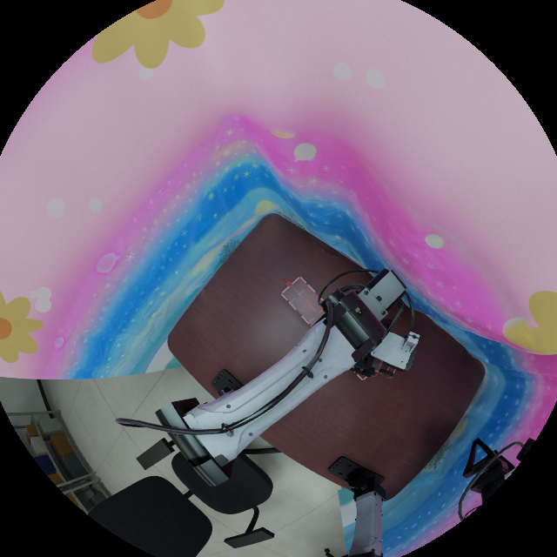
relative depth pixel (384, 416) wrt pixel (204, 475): 35 cm
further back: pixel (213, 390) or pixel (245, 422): Pixel (213, 390)
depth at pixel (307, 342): 20 cm
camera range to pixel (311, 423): 50 cm
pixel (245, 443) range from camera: 15 cm
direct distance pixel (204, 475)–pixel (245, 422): 7 cm
